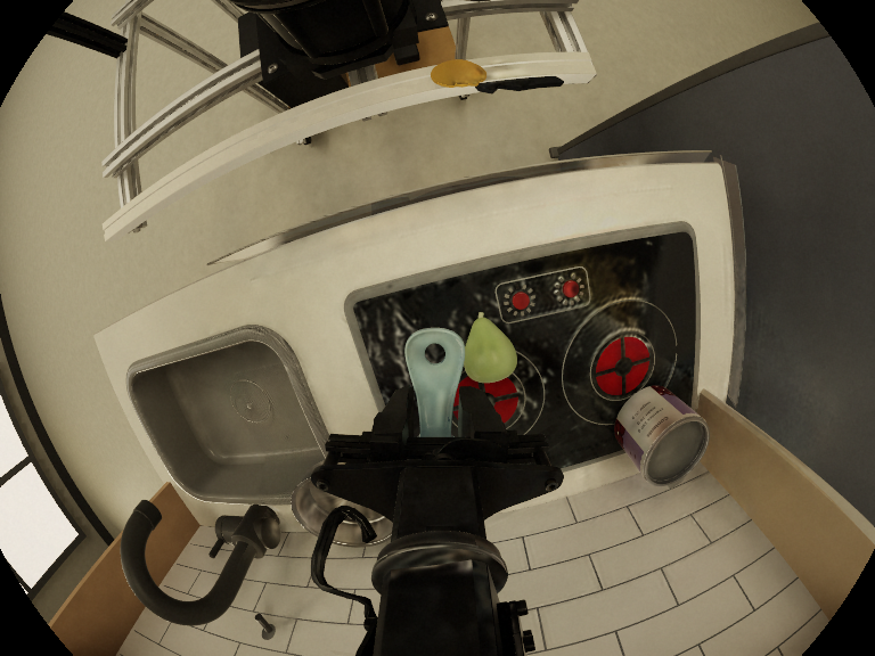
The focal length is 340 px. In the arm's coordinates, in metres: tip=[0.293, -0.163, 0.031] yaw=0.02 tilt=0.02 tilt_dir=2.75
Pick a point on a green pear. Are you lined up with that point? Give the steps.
Green pear: pixel (497, 362)
Spot straight below the gripper: (437, 364)
Error right in the image ≈ 0.036 m
Error up in the image ≈ 0.015 m
Image right, in the arm's axes = (cos(yaw), sin(yaw)) = (cos(0.02), sin(0.02)) = (1.000, 0.020)
Image up, in the arm's axes = (-sin(yaw), cos(yaw)) = (-0.020, 1.000)
Move = error right * image right + error up * image up = 0.036 * (1.000, 0.020) + 0.015 * (-0.020, 1.000) = (0.036, 0.016) m
Goal = tip + move = (0.293, -0.163) + (0.036, 0.016) = (0.329, -0.147) m
Distance to move = sqrt(0.036^2 + 0.016^2) = 0.039 m
Lined up (within 0.02 m)? 0.039 >= 0.02, so no
